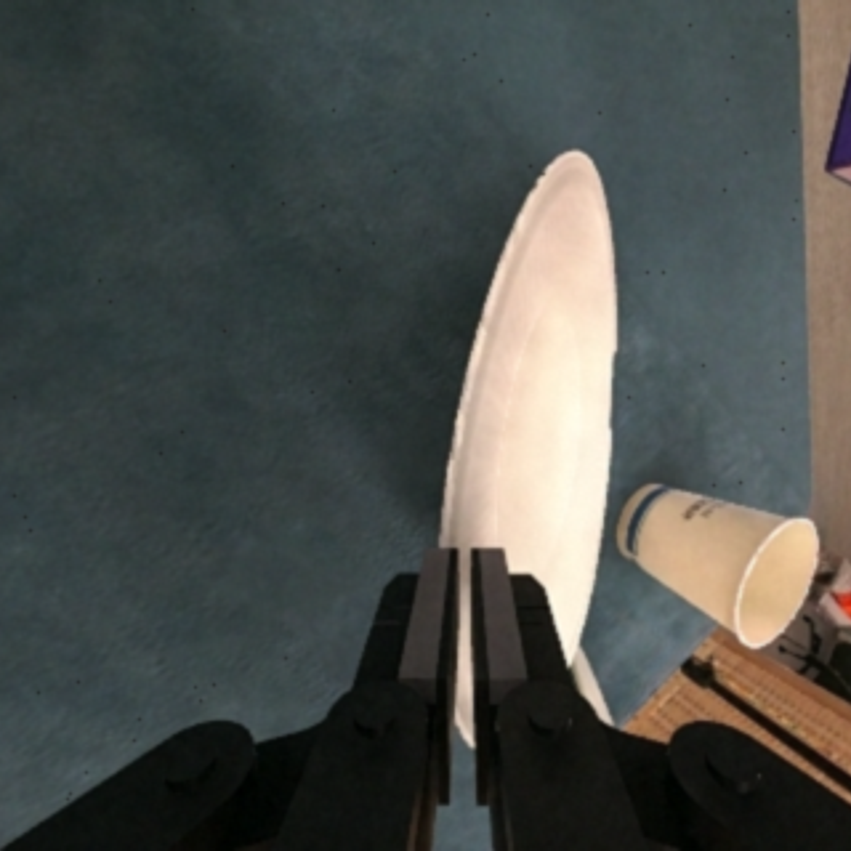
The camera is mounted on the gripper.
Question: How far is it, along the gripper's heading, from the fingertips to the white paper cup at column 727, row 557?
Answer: 12.9 centimeters

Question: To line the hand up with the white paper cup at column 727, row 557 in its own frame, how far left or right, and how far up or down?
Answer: right 12.9 centimeters, then down 6.5 centimeters

